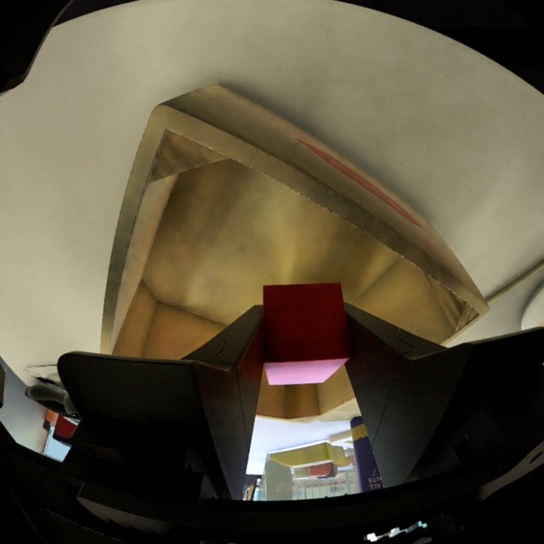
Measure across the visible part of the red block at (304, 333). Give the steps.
True span ≈ 2.9 cm
Opposite edges: (263, 335), (347, 332)
Apparent span = √((347 − 263)² + (335 − 332)²) = 84 px
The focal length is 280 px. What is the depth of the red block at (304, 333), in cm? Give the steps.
Distance = focal length × true span ÷ apparent span = 280 × 2.9 ÷ 84 = 9.7 cm
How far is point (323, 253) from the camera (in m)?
0.142
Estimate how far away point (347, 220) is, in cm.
6.1
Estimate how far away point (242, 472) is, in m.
0.063
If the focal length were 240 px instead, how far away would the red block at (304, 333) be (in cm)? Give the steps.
Distance = focal length × true span ÷ apparent span = 240 × 2.9 ÷ 84 = 8.3 cm
